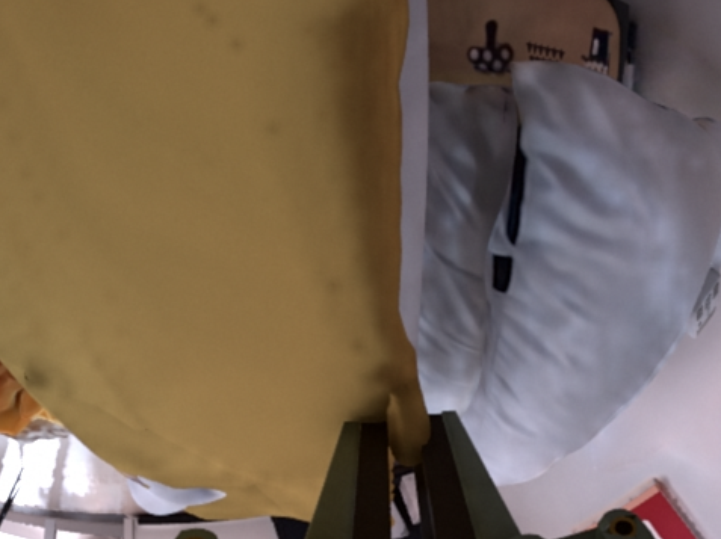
How far ahead of the fingertips, in the direction they point, is the white pillow at [576, 311]? approx. 181 millimeters
Is the white pillow at [576, 311] left or right of the robot hand? right
